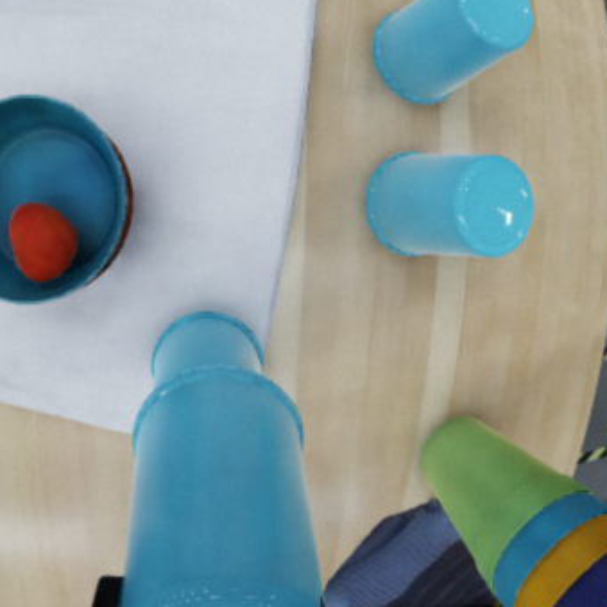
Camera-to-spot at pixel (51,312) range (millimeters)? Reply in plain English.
About 316 mm.
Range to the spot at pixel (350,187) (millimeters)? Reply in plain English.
I'd say 343 mm.
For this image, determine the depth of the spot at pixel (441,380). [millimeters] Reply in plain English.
Depth: 388 mm.
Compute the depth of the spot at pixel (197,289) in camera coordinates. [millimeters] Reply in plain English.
That's 333 mm.
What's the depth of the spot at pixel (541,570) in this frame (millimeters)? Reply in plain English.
Somewhere near 221 mm.
